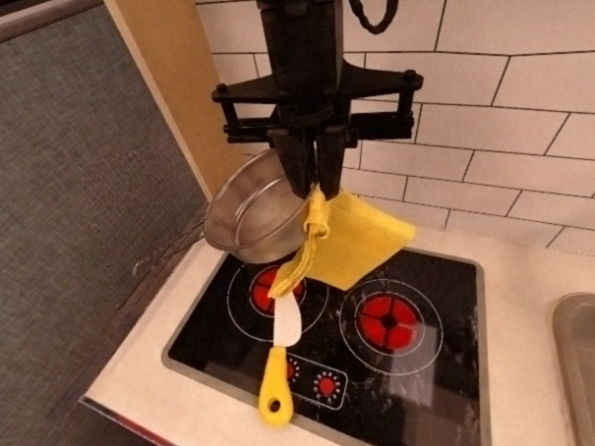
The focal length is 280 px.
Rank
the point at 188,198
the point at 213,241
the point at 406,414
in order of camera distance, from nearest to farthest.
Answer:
the point at 213,241, the point at 406,414, the point at 188,198

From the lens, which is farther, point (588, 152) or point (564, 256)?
point (564, 256)

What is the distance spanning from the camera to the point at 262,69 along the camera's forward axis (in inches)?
10.29

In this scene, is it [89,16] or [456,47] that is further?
[89,16]

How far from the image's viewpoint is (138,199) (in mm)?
367

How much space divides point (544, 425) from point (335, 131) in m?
0.258

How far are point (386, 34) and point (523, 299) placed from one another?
0.857ft

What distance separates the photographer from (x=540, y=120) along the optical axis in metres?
0.213

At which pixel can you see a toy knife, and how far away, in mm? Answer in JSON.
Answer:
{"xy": [292, 322], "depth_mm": 267}

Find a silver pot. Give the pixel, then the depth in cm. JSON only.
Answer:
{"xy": [276, 215], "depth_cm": 21.7}

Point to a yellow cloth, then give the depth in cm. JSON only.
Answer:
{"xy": [352, 229], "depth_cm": 20.7}

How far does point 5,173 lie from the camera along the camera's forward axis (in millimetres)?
241

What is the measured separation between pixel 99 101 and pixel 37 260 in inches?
6.82

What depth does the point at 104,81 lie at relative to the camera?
11.93 inches

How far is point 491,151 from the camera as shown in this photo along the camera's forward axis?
24.3cm

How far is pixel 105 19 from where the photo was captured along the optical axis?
0.294m

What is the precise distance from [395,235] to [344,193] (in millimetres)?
50

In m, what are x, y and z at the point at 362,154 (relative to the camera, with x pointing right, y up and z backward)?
(0.067, 0.070, -0.291)

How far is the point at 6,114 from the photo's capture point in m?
0.235

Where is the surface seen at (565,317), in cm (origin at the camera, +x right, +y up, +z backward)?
(23.2, -8.3, -24.3)
